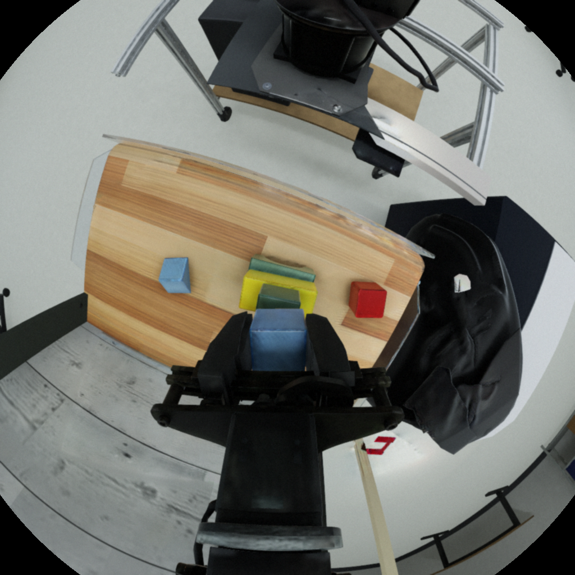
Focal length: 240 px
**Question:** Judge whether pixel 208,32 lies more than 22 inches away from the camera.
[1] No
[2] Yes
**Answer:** 1

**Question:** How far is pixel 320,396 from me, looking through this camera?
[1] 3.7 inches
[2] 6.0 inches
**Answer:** 1

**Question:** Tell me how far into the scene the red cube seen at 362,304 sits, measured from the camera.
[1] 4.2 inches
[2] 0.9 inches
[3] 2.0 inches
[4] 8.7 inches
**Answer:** 4

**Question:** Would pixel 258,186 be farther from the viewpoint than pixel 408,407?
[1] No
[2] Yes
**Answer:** 1

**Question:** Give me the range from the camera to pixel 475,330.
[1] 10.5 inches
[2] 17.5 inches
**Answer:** 1

